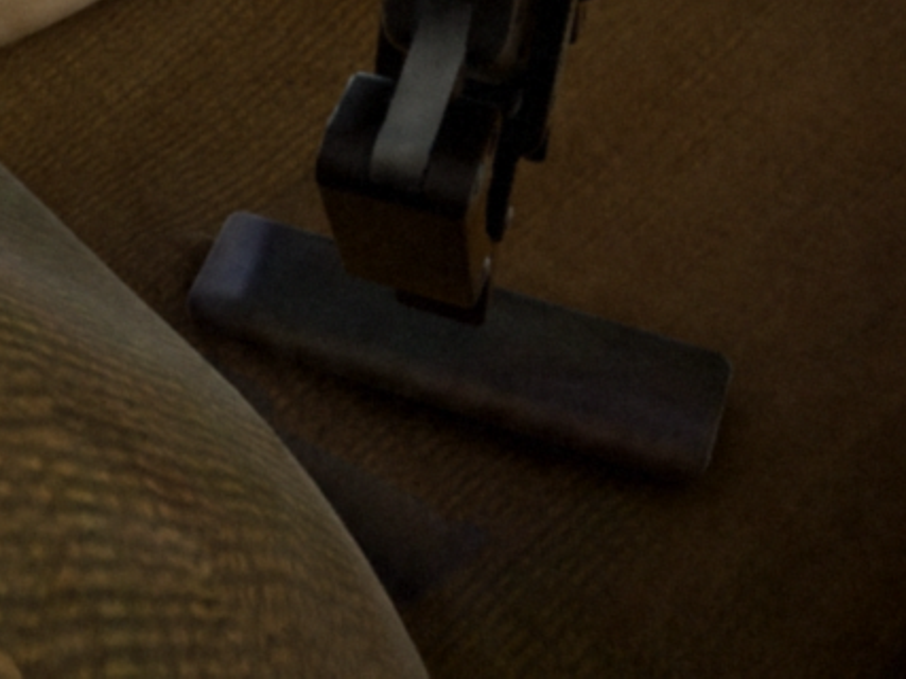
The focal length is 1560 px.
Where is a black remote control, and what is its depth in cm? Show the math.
Position in the image: (497, 366)
Opposite edges: (206, 261), (718, 424)
Size in the image = √((718 − 206)² + (424 − 261)²) = 537 px
Physical size ≈ 14.7 cm
Distance from the camera = focal length × physical size ÷ size in the image = 1560 × 14.7 ÷ 537 = 42.7 cm
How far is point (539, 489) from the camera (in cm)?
41.7
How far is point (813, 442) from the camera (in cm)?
42.2
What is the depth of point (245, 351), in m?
0.443
